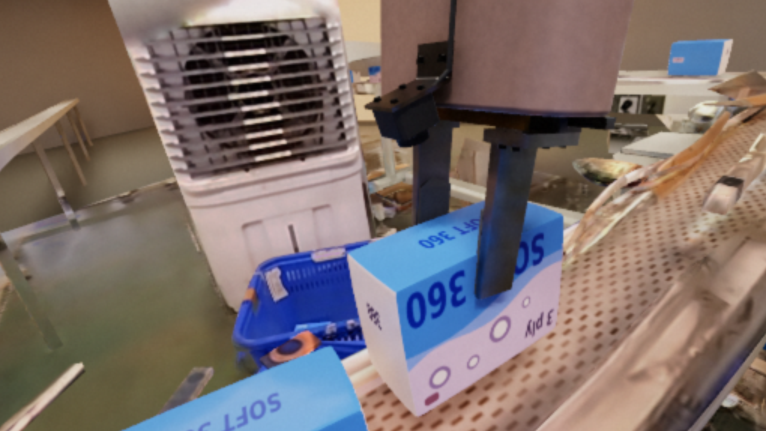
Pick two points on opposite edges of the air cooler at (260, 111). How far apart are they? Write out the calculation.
Physical size ≈ 68.8 cm
Edge pixels: (165, 148), (349, 77)
Apparent size = √((349 − 165)² + (148 − 77)²) = 197 px
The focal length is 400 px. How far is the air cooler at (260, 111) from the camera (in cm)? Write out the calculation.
Depth = focal length × physical size / apparent size = 400 × 68.8 / 197 = 139.7 cm
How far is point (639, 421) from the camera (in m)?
0.263
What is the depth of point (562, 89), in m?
0.152
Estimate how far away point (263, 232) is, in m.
1.544
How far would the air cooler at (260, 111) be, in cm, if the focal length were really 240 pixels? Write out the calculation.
Depth = focal length × physical size / apparent size = 240 × 68.8 / 197 = 83.8 cm
